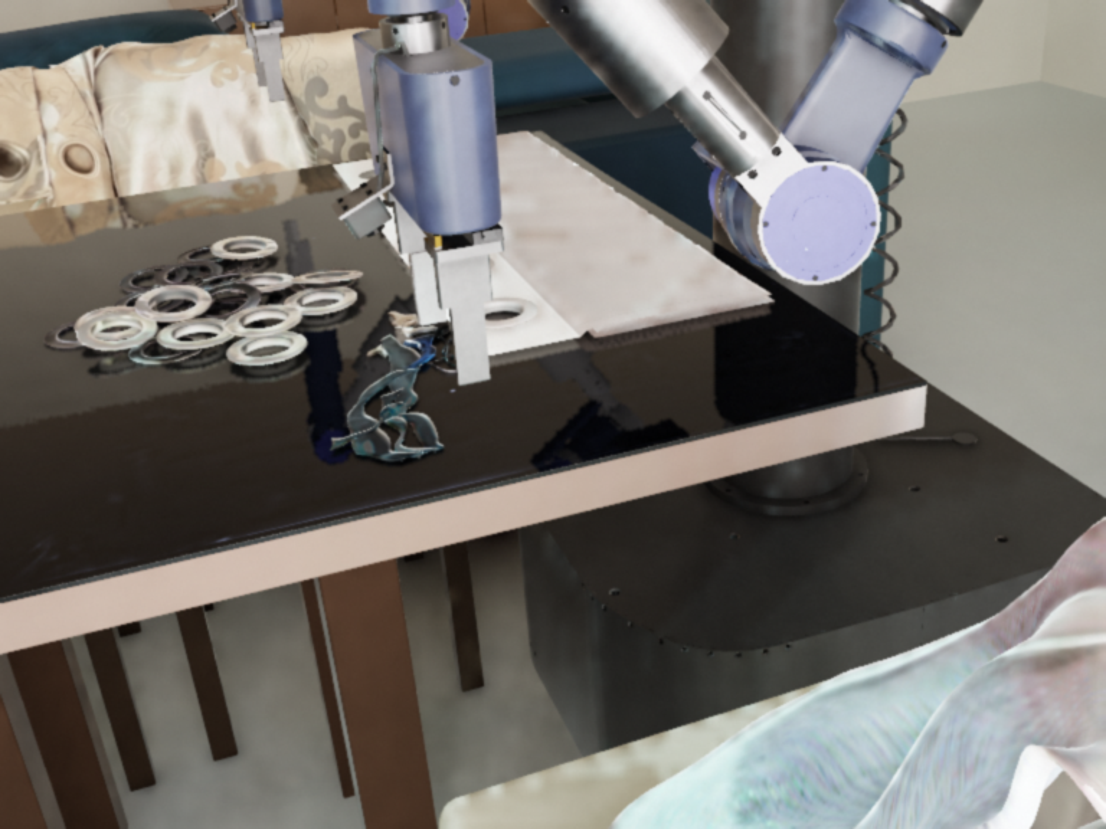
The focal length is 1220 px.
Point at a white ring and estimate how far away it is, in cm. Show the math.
Location: (271, 248)
Edge pixels: (210, 248), (277, 248)
Size in pixels = 277 - 210 = 67 px
Actual size ≈ 6.7 cm
Depth = focal length · actual size / size in pixels = 1220 · 6.7 / 67 = 122.0 cm
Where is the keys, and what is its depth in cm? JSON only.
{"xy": [408, 364], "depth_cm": 97.4}
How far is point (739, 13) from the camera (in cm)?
115.8
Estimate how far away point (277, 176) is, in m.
1.521
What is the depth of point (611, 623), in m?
1.240
